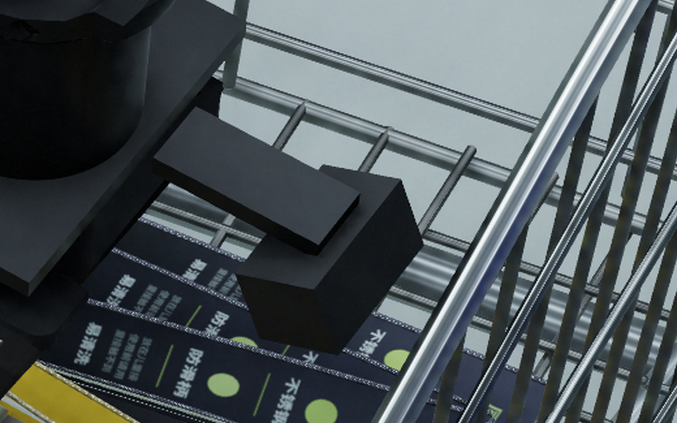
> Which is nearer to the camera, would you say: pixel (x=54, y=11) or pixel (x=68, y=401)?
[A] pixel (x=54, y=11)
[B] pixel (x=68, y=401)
A
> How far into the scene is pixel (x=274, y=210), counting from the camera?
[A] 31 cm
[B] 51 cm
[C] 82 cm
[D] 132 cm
D
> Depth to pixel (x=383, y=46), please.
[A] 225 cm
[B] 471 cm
A
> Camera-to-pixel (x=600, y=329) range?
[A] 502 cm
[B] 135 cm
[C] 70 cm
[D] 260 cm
B
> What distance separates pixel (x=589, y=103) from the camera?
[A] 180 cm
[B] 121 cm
B
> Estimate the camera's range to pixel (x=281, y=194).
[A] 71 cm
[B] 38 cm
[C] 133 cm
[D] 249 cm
C
